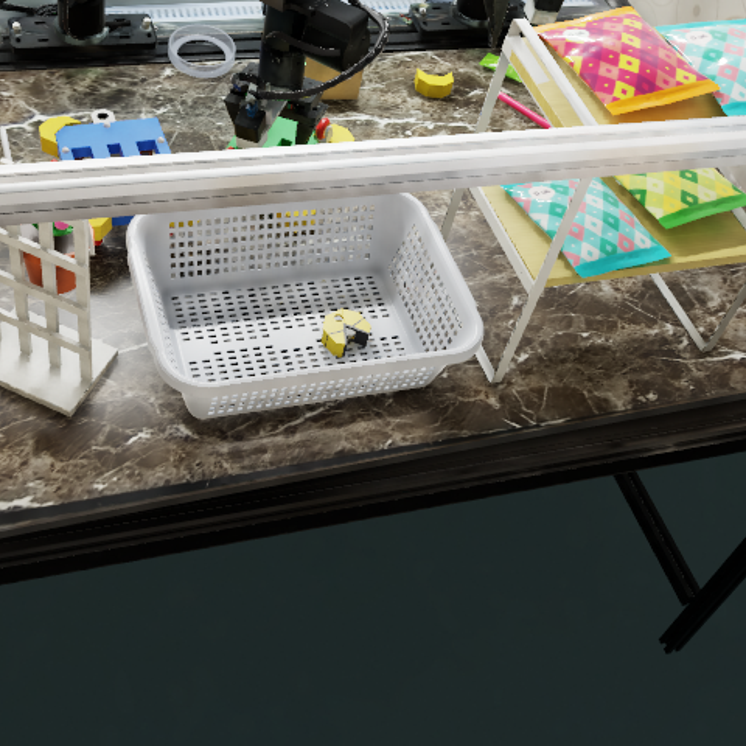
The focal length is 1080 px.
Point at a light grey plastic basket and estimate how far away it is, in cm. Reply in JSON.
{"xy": [154, 235], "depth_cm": 121.5}
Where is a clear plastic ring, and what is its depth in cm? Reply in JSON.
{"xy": [187, 31], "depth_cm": 159.2}
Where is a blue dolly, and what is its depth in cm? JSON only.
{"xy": [90, 137], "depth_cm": 134.0}
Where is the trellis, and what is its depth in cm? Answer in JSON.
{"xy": [24, 345], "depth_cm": 116.2}
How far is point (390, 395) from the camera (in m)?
1.222
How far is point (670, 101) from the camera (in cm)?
104.5
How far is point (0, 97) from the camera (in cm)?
145.7
